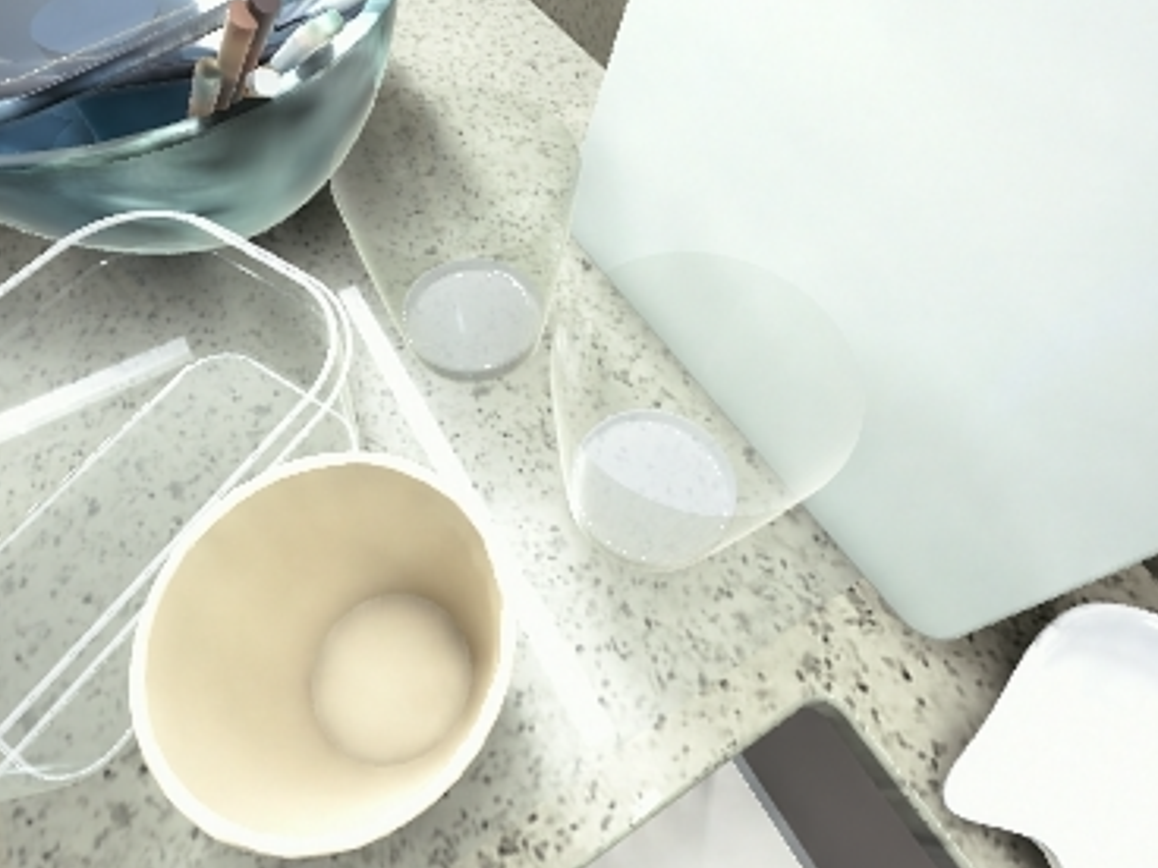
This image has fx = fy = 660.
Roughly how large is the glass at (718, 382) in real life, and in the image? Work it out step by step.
Actual size: about 9.5 cm
Endpoints: (560, 462), (836, 324)
Apparent size = sqrt((836 - 560)^2 + (462 - 324)^2) = 309 px
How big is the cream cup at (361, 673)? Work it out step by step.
Actual size: about 8.9 cm
Endpoints: (160, 573), (487, 737)
Apparent size = sqrt((487 - 160)^2 + (737 - 573)^2) = 366 px
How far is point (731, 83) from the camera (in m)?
0.234
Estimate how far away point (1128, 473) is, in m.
0.171
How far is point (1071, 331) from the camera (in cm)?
17.2
